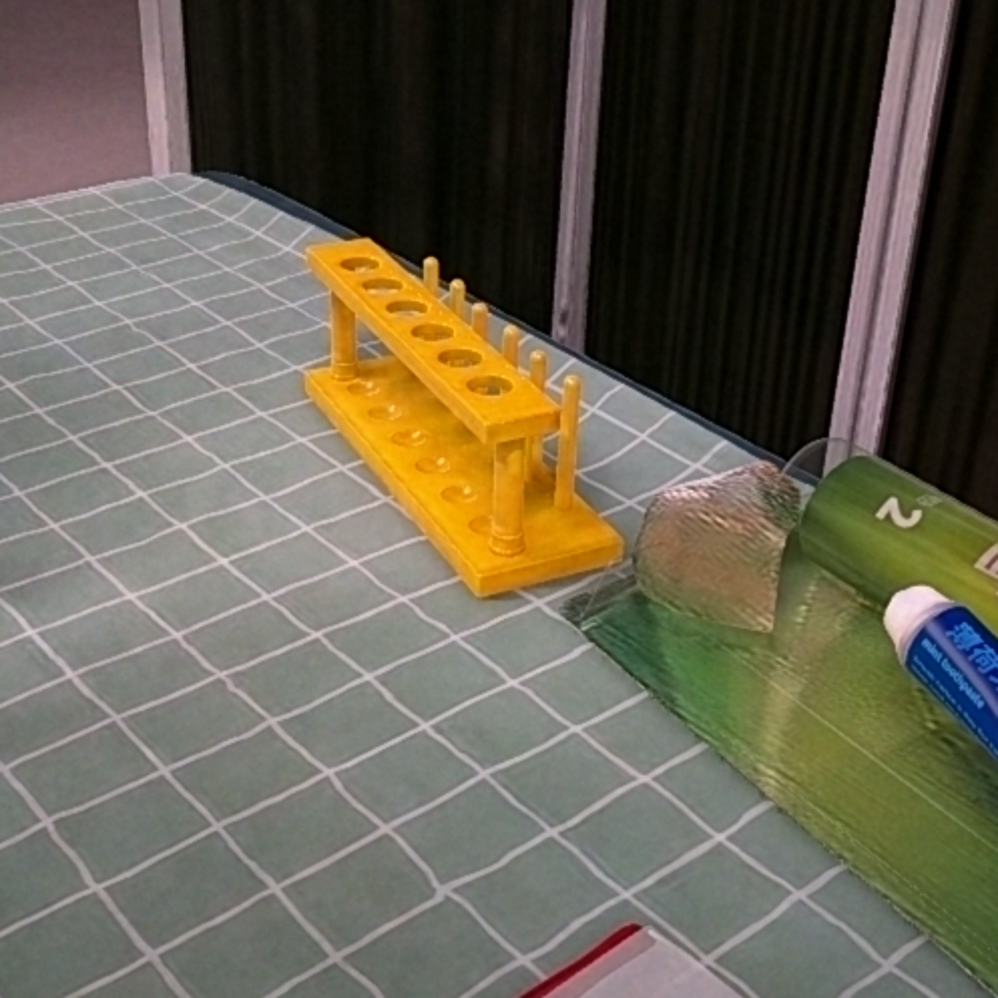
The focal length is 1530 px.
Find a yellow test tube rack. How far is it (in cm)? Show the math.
Pixel: (476, 452)
Opposite edges: (375, 475), (517, 357)
Span in pixels = sqrt((517 - 375)^2 + (475 - 357)^2) = 185 px
Physical span: about 9.5 cm
Distance = focal length * physical span / span in pixels = 1530 * 9.5 / 185 = 78.6 cm
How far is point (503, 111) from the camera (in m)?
1.466
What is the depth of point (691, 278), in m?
1.364
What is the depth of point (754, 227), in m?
1.250
